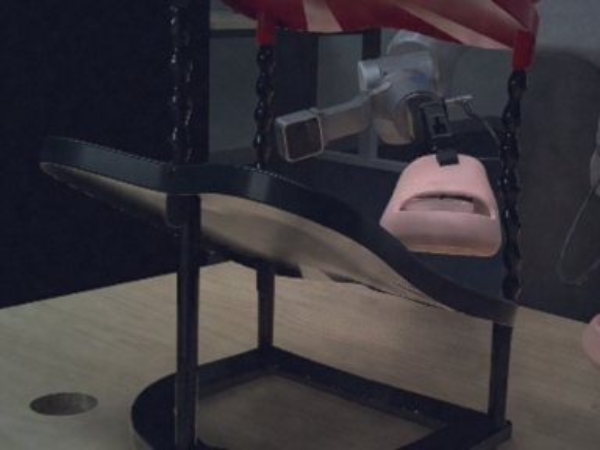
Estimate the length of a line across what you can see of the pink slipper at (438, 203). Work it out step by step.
Physical span ~ 9.6 cm
Opposite edges: (390, 201), (496, 206)
Span in pixels = sqrt((496 - 390)**2 + (206 - 201)**2) = 106 px
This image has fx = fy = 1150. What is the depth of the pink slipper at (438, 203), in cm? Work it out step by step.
Distance = focal length * physical span / span in pixels = 1150 * 9.6 / 106 = 104.2 cm
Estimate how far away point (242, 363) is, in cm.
98.9
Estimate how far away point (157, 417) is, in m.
0.852
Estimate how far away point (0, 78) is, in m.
2.280
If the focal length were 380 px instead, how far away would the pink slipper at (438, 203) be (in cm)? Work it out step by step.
Distance = focal length * physical span / span in pixels = 380 * 9.6 / 106 = 34.4 cm
